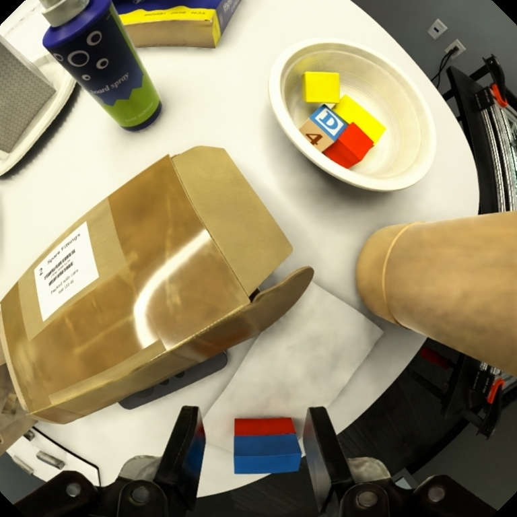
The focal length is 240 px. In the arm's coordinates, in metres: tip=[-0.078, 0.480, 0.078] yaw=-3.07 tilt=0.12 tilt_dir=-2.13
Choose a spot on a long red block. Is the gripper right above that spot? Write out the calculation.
Long red block: pixel (240, 423)
Going straight down, the gripper lands at: (246, 325)
Offset right in the image ~ -0.008 m
Offset up in the image ~ -0.103 m
Image right, in the arm's axes = (cos(yaw), sin(yaw)) = (cos(-3.07), sin(-3.07)) = (-0.997, -0.072)
Image up, in the arm's axes = (-sin(yaw), cos(yaw)) = (0.072, -0.997)
Move = offset right * image right + offset up * image up = -0.008 * (-0.997, -0.072) + (-0.103) * (0.072, -0.997) = (0.001, 0.103) m
Goal = tip + move = (-0.078, 0.480) + (0.001, 0.103) = (-0.077, 0.583) m
Distance to move = sqrt(0.001**2 + 0.103**2) = 0.103 m
Lined up (within 0.02 m)? 0.103 >= 0.02, so no
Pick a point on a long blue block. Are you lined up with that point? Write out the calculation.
Long blue block: pixel (273, 446)
Going straight down, the gripper lands at: (246, 325)
Offset right in the image ~ 0.021 m
Offset up in the image ~ -0.105 m
Image right, in the arm's axes = (cos(yaw), sin(yaw)) = (cos(-3.07), sin(-3.07)) = (-0.997, -0.072)
Image up, in the arm's axes = (-sin(yaw), cos(yaw)) = (0.072, -0.997)
Move = offset right * image right + offset up * image up = 0.021 * (-0.997, -0.072) + (-0.105) * (0.072, -0.997) = (-0.028, 0.103) m
Goal = tip + move = (-0.078, 0.480) + (-0.028, 0.103) = (-0.106, 0.583) m
Distance to move = sqrt((-0.028)**2 + 0.103**2) = 0.107 m
Lined up (within 0.02 m)? 0.107 >= 0.02, so no
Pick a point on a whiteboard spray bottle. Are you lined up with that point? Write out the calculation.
Whiteboard spray bottle: pixel (90, 52)
Going straight down, the gripper lands at: (246, 325)
Offset right in the image ~ -0.101 m
Offset up in the image ~ 0.190 m
Image right, in the arm's axes = (cos(yaw), sin(yaw)) = (cos(-3.07), sin(-3.07)) = (-0.997, -0.072)
Image up, in the arm's axes = (-sin(yaw), cos(yaw)) = (0.072, -0.997)
Move = offset right * image right + offset up * image up = -0.101 * (-0.997, -0.072) + 0.190 * (0.072, -0.997) = (0.114, -0.182) m
Goal = tip + move = (-0.078, 0.480) + (0.114, -0.182) = (0.036, 0.298) m
Distance to move = sqrt(0.114**2 + (-0.182)**2) = 0.215 m
Lined up (within 0.02 m)? 0.215 >= 0.02, so no
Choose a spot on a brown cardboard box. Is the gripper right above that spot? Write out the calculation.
Brown cardboard box: pixel (196, 230)
Going straight down, the gripper lands at: (246, 325)
Offset right in the image ~ -0.029 m
Offset up in the image ~ 0.078 m
Image right, in the arm's axes = (cos(yaw), sin(yaw)) = (cos(-3.07), sin(-3.07)) = (-0.997, -0.072)
Image up, in the arm's axes = (-sin(yaw), cos(yaw)) = (0.072, -0.997)
Move = offset right * image right + offset up * image up = -0.029 * (-0.997, -0.072) + 0.078 * (0.072, -0.997) = (0.035, -0.076) m
Goal = tip + move = (-0.078, 0.480) + (0.035, -0.076) = (-0.043, 0.404) m
Distance to move = sqrt(0.035**2 + (-0.076)**2) = 0.084 m
Lined up (within 0.02 m)? 0.084 >= 0.02, so no
